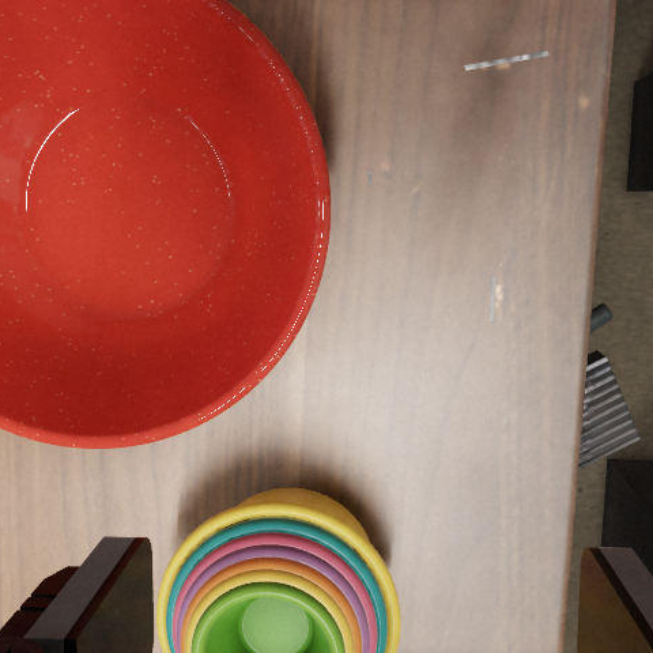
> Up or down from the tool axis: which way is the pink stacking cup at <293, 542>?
In gripper coordinates, the vertical direction toward the pink stacking cup at <293, 542> is down.
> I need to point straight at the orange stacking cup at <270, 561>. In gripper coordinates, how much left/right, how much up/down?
It's 0.032m left and 0.055m down in the gripper's frame.
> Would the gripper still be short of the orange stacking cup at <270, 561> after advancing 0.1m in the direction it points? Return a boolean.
true
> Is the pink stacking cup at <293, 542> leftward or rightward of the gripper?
For the pink stacking cup at <293, 542>, it's left.
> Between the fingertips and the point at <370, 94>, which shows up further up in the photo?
The point at <370, 94> is further up in the photo.
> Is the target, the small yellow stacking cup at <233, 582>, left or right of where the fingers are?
Easy: left.
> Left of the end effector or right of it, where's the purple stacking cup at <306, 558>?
For the purple stacking cup at <306, 558>, it's left.
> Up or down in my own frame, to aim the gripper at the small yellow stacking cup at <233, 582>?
To aim directly at the small yellow stacking cup at <233, 582>, the end effector must shift, in its own frame, down.
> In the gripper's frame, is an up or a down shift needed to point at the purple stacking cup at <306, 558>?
To aim directly at the purple stacking cup at <306, 558>, the end effector must shift, in its own frame, down.
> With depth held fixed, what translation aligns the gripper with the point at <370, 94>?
The offset is 0.000m right and 0.101m up.
